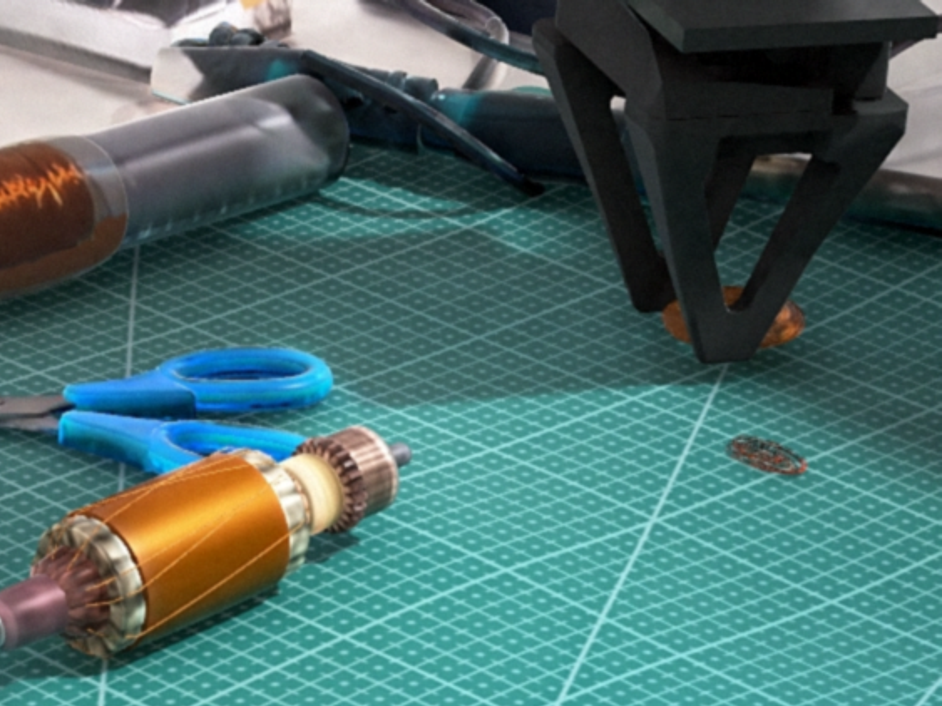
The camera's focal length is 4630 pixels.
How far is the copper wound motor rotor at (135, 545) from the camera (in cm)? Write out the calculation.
Physical size ≈ 3.3 cm
Opposite edges: (114, 493), (172, 634)
Apparent size = sqrt((172 - 114)^2 + (634 - 493)^2) = 152 px
Distance from the camera = focal length * physical size / apparent size = 4630 * 3.3 / 152 = 100.5 cm
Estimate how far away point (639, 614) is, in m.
1.024
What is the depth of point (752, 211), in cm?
125.0
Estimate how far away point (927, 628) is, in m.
1.035
